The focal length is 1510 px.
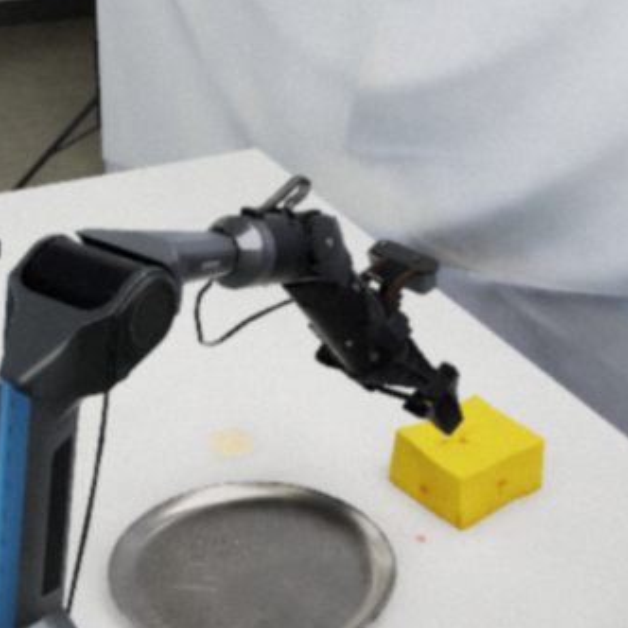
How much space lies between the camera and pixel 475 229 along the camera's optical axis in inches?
86.01

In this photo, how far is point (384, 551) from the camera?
1.44 m

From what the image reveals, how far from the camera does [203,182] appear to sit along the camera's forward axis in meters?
2.20

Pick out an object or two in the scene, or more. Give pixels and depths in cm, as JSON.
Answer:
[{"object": "yellow sponge", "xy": [468, 483], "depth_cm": 146.7}, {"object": "plate", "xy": [218, 541], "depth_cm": 145.9}]

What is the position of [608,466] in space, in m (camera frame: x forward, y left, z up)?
(1.588, -0.311, -0.161)

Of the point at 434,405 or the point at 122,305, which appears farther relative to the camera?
the point at 434,405

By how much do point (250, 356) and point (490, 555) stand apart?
43.8 centimetres

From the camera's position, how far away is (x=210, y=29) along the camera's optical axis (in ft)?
9.95

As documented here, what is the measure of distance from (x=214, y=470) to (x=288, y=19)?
1313mm

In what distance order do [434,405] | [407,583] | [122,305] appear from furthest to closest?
[407,583], [434,405], [122,305]

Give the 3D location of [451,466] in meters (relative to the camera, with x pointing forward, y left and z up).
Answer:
(1.475, -0.134, -0.149)

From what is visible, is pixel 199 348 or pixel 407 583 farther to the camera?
pixel 199 348

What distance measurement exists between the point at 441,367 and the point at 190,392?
45.7 cm

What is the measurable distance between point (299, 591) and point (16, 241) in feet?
2.63

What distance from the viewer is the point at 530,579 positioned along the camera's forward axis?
1.42 metres

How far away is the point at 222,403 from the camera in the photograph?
167.7cm

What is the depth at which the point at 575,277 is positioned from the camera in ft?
6.73

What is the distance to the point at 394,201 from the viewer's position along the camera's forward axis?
2410 mm
